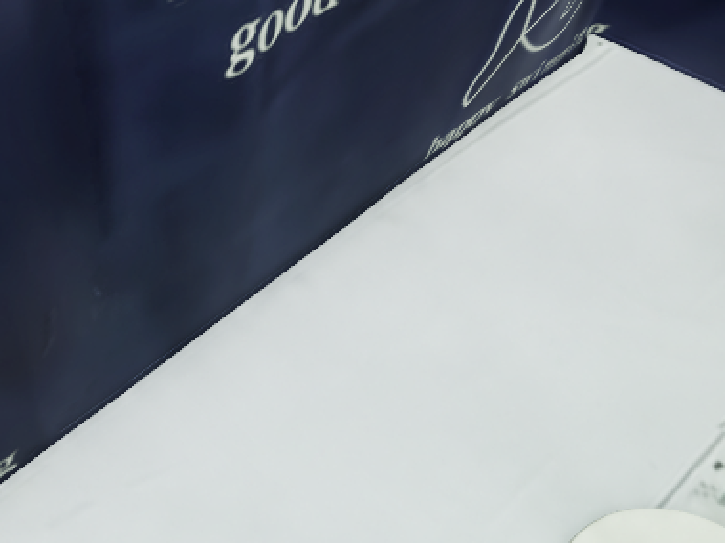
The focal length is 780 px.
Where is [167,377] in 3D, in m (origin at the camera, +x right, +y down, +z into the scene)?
(-0.131, 0.071, 0.512)

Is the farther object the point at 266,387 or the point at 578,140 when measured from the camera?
the point at 578,140

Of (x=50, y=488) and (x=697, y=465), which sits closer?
(x=50, y=488)

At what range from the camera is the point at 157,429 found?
0.488 m

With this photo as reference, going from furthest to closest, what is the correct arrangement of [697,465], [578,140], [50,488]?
[578,140]
[697,465]
[50,488]

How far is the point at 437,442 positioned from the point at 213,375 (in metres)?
0.150

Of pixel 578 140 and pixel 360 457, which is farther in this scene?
pixel 578 140

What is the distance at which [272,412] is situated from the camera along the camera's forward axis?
50.4cm

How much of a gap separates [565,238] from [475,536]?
0.250 metres

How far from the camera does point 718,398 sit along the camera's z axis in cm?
54.1

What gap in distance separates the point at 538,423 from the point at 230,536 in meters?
0.205

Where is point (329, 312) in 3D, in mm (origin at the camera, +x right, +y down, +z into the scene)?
(-25, 29, 557)

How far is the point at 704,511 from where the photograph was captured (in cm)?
49.1

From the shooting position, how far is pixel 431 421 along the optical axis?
51.1 cm

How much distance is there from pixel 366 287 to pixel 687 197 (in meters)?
0.276

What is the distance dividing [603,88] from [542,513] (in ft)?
1.378

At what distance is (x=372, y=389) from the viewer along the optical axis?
52.1 centimetres

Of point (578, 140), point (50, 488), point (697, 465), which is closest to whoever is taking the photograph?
point (50, 488)

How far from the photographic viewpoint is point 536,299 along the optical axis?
580 millimetres

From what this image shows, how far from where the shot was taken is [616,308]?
1.905 ft

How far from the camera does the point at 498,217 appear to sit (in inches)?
24.76

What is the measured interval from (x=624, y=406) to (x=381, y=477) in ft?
0.545

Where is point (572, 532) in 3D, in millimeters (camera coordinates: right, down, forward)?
(117, 149, 475)
